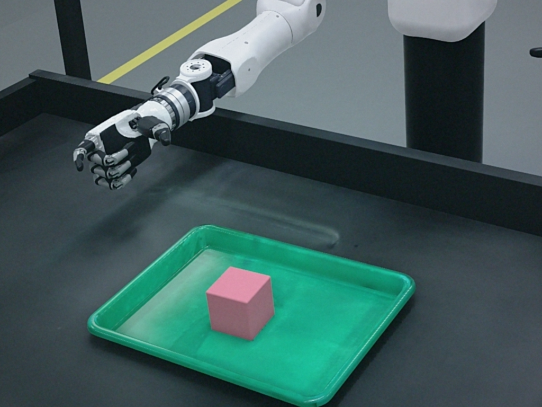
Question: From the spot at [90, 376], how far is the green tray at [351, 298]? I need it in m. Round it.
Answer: Around 0.3 m

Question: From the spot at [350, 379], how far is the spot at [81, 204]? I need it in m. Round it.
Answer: Around 0.6 m

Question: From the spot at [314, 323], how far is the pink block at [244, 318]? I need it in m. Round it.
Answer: Around 0.1 m

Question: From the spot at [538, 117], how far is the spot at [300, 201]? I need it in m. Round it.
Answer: Around 1.8 m

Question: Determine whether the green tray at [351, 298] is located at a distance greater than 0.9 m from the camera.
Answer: Yes

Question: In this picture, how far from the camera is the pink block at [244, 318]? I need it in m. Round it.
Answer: Around 1.2 m

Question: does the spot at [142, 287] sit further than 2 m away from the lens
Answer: No

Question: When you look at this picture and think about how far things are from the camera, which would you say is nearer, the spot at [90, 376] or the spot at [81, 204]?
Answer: The spot at [90, 376]

